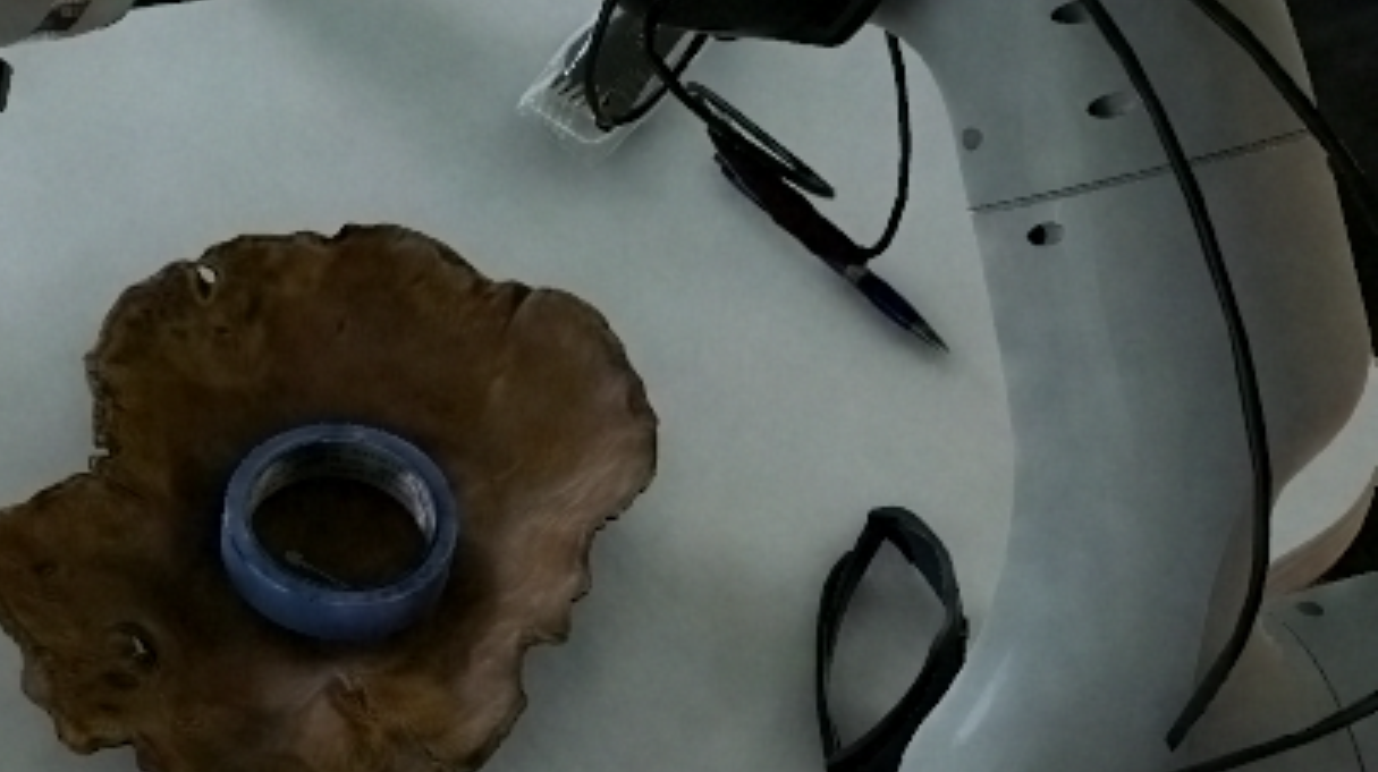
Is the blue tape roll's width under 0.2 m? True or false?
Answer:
True
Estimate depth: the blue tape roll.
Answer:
2.02 m
